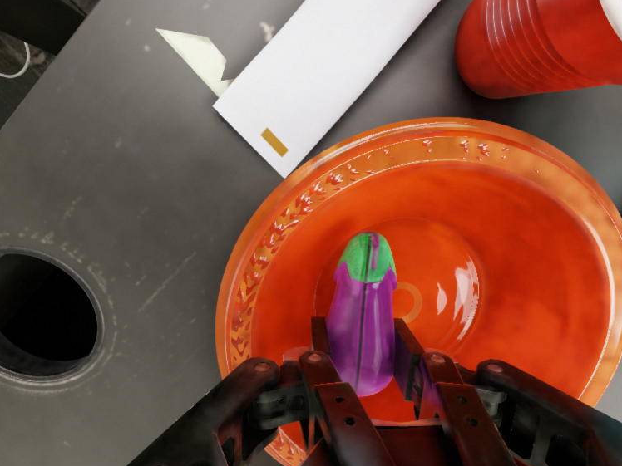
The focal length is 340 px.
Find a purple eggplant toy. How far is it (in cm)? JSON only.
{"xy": [356, 275], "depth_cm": 14.4}
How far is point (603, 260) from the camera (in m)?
0.136
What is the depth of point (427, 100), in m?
0.166
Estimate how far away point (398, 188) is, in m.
0.147
